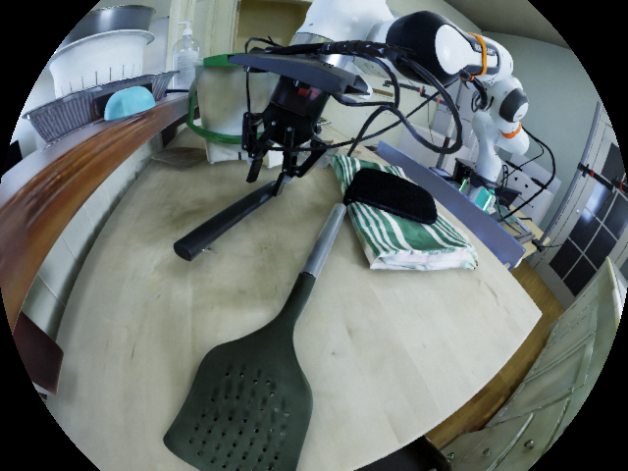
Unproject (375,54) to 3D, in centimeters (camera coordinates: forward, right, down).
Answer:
(11.5, 4.4, -12.9)

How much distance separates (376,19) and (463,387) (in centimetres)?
44.3

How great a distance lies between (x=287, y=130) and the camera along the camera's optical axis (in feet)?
0.863

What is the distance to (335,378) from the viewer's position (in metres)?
0.149

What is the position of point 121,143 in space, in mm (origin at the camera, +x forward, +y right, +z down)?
(140, -186, -88)

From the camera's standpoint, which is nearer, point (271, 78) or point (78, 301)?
point (78, 301)

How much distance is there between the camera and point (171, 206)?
0.987ft

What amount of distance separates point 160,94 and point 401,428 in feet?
2.009

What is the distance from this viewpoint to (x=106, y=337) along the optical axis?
128 mm

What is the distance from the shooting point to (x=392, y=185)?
0.368m

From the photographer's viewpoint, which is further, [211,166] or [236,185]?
[211,166]

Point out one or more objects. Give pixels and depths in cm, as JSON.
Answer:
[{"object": "spatula", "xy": [252, 352], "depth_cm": 12.9}, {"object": "light blue bowl", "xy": [134, 102], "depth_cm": 16.0}, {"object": "striped green towel", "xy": [444, 240], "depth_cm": 28.0}, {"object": "black pot holder", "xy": [394, 201], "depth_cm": 33.5}]

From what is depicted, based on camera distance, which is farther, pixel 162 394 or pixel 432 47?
pixel 432 47

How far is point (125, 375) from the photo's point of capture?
0.110 m

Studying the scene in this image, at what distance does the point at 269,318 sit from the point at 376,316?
103mm

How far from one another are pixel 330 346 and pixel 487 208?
93.3 centimetres

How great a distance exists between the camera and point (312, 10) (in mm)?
169

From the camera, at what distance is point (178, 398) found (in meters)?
0.113
